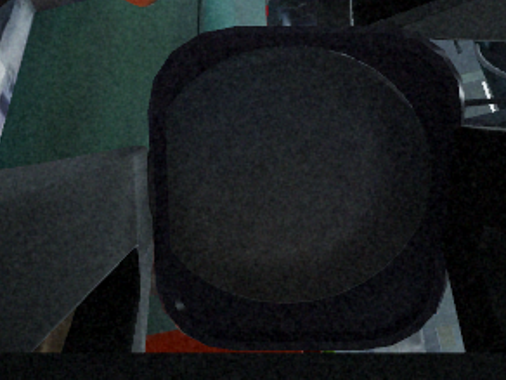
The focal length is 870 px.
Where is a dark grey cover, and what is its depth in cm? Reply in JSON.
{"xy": [328, 176], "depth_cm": 10.1}
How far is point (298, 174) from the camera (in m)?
0.101
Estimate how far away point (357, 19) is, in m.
0.290
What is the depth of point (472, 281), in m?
0.091
